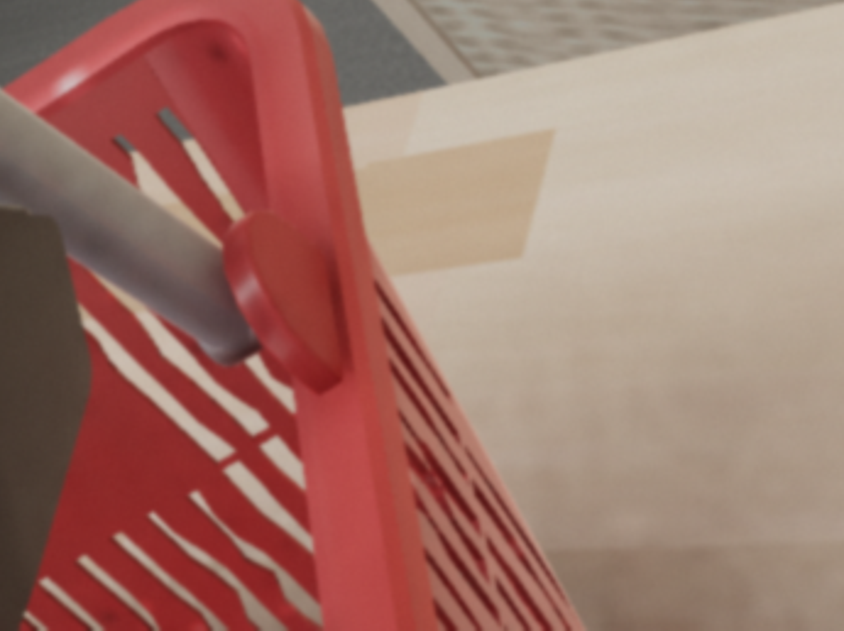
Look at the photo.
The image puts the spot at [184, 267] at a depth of 15.2 cm.
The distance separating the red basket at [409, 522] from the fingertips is 6.6 cm.
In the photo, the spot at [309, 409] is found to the left of the gripper.
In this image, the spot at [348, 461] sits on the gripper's left.
